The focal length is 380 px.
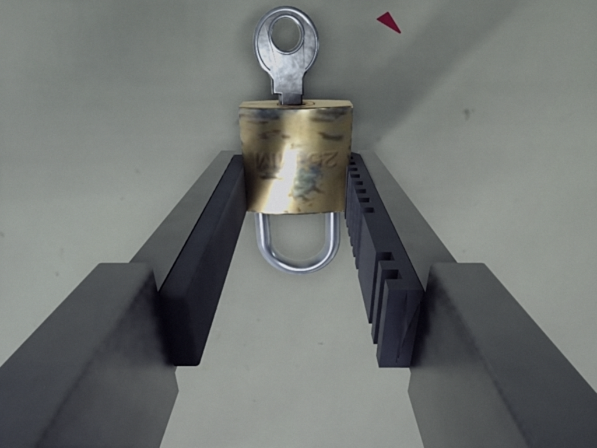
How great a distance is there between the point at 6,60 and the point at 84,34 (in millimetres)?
23

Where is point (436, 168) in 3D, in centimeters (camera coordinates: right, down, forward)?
(4.2, -1.7, 11.4)

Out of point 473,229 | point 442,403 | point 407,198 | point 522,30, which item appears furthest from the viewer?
point 473,229

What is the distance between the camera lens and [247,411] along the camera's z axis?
5.85 inches

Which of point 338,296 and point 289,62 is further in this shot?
point 338,296

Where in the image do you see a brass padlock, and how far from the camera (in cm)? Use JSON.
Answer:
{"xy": [310, 132], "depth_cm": 7.8}

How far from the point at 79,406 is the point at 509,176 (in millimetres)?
123

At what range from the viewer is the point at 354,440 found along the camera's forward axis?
0.511 feet

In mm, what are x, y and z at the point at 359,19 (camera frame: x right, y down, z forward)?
(16, -53, 99)

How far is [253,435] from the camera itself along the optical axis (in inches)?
6.04

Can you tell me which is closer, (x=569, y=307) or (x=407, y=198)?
(x=407, y=198)

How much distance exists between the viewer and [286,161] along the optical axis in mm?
80

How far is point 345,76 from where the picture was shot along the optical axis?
0.104 metres

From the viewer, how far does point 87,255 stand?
12.2cm

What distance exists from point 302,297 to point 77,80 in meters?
0.093

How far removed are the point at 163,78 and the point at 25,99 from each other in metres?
0.039

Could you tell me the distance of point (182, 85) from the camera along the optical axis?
0.104 meters

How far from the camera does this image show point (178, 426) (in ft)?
0.494
